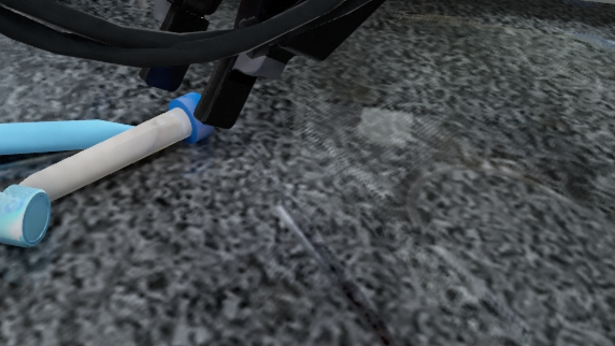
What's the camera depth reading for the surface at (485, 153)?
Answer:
13.0 in
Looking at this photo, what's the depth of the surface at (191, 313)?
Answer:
9.0 in
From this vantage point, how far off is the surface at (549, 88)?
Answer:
15.5 in
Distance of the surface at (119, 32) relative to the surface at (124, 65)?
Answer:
0.3 in
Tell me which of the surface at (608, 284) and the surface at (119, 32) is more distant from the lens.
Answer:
the surface at (608, 284)
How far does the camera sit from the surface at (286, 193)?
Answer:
11.3 in
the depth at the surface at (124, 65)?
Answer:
5.7 in
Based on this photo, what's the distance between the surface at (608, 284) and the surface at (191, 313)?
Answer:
6.1 in
